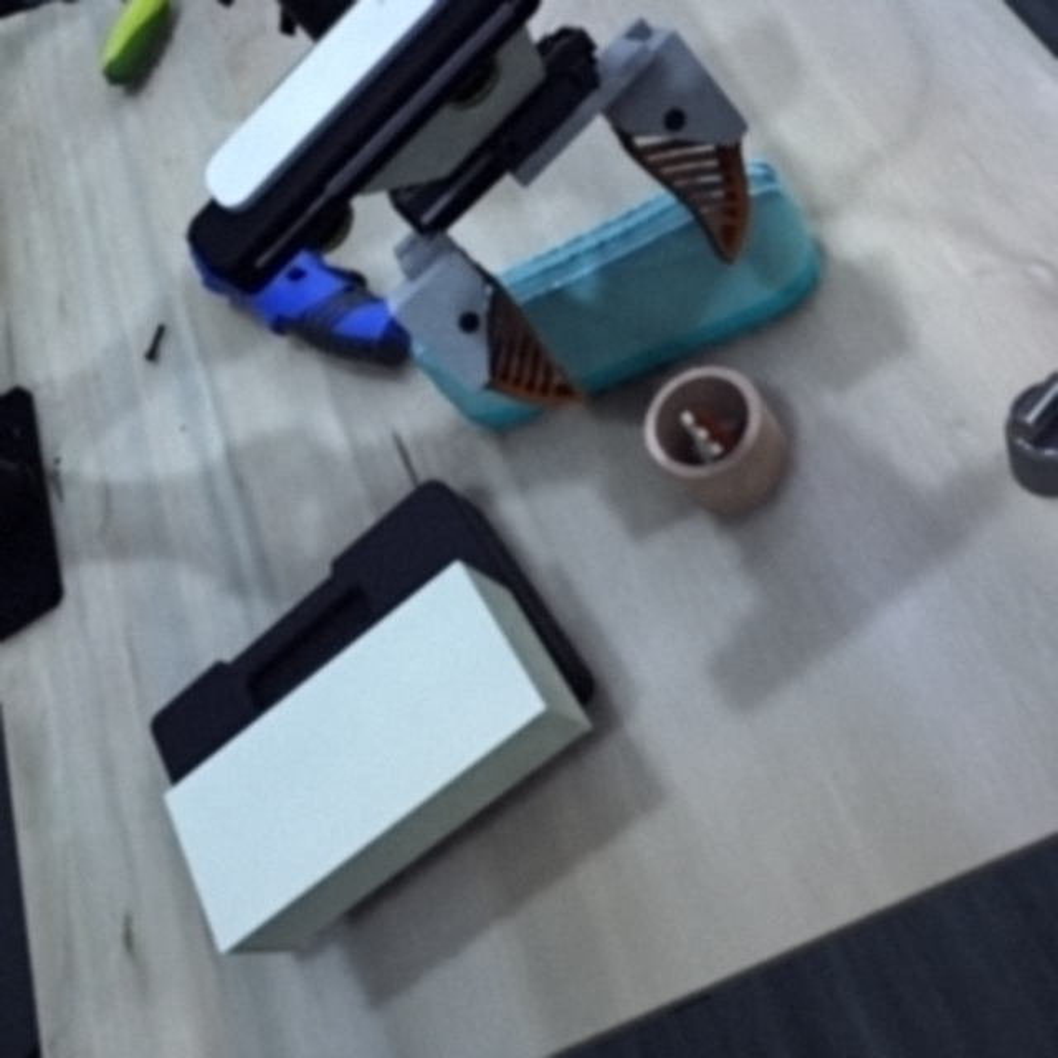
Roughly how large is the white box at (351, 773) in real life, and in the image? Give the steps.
Real size ≈ 19.7 cm
Edges: (198, 889), (537, 635)
Size in the image = √((537 − 198)² + (889 − 635)²) = 424 px
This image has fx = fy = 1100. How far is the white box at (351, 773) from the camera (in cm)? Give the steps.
Distance = focal length × real size / size in the image = 1100 × 19.7 / 424 = 51.1 cm
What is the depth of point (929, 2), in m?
0.61
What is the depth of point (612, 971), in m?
0.52
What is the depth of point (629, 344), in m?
0.59
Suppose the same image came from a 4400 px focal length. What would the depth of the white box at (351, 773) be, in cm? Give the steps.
Distance = focal length × real size / size in the image = 4400 × 19.7 / 424 = 204.4 cm
